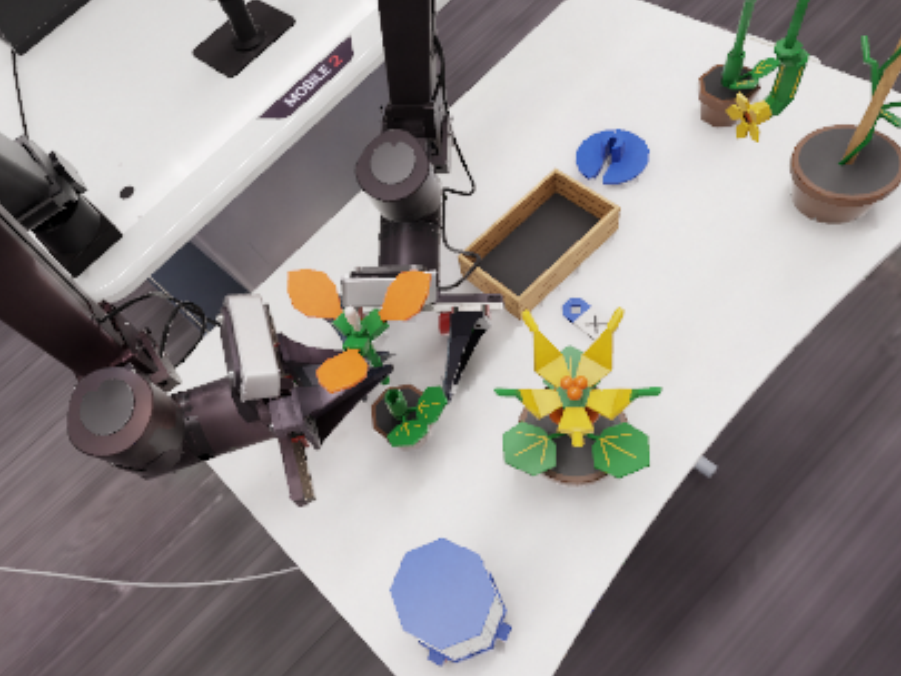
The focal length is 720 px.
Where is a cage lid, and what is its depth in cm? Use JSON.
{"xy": [635, 161], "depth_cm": 72.8}
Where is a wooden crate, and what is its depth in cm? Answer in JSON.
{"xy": [535, 259], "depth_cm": 70.8}
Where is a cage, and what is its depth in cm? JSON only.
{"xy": [457, 592], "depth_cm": 49.0}
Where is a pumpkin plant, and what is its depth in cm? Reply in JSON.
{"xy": [572, 452], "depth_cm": 56.3}
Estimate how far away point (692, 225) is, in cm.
68.7
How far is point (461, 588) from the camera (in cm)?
49.0
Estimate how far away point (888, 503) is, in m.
1.11
